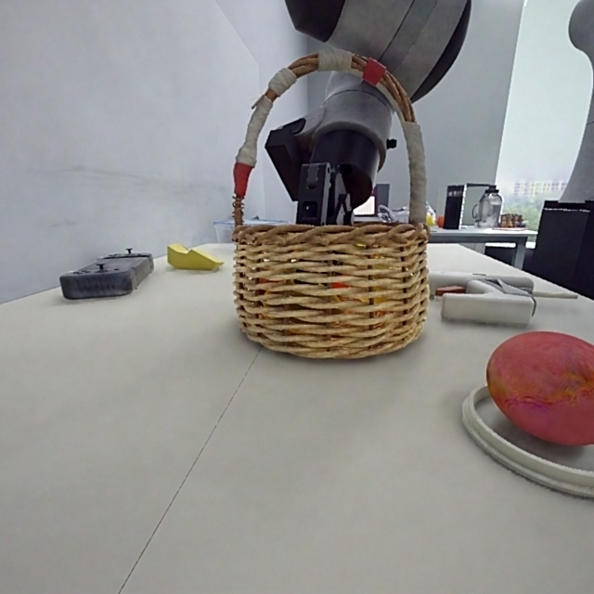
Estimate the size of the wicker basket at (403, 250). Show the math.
Actual size ≈ 28.0 cm
Opposite edges: (328, 358), (335, 49)
Size in pixels = √((335 - 328)² + (358 - 49)²) = 309 px
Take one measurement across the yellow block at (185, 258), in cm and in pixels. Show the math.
Actual size ≈ 10.9 cm
Opposite edges: (167, 253), (217, 267)
Size in pixels = √((217 - 167)² + (267 - 253)²) = 52 px
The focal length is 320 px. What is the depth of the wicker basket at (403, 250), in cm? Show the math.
Distance = focal length × actual size / size in pixels = 320 × 28.0 / 309 = 29.0 cm
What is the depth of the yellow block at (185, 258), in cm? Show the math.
Distance = focal length × actual size / size in pixels = 320 × 10.9 / 52 = 67.1 cm
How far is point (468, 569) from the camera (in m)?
0.118
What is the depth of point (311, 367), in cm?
26.2
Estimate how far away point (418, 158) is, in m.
0.320
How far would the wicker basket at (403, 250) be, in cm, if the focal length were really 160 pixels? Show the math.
Distance = focal length × actual size / size in pixels = 160 × 28.0 / 309 = 14.5 cm
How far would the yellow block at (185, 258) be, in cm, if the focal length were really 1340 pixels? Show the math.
Distance = focal length × actual size / size in pixels = 1340 × 10.9 / 52 = 280.9 cm
